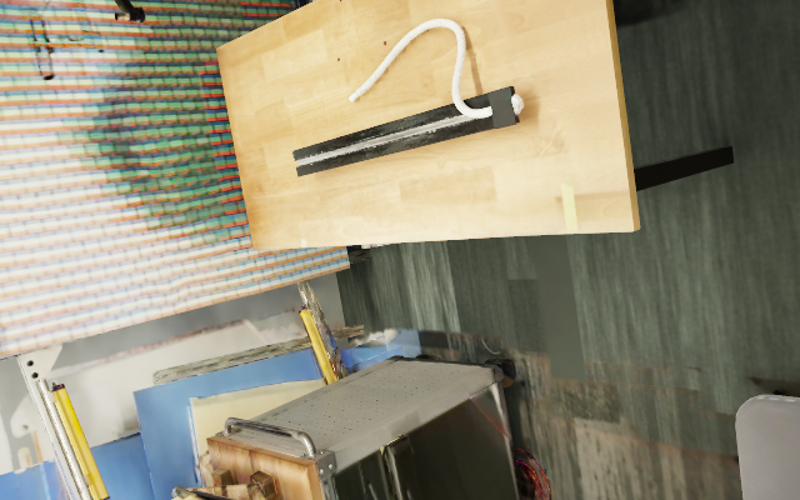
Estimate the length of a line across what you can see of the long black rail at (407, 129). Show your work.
Actual size ≈ 6.7 cm
Edges: (405, 117), (412, 148)
Size in the image = sqrt((412 - 405)^2 + (148 - 117)^2) = 32 px
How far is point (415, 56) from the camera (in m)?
1.41
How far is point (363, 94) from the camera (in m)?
1.54
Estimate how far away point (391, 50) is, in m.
1.43
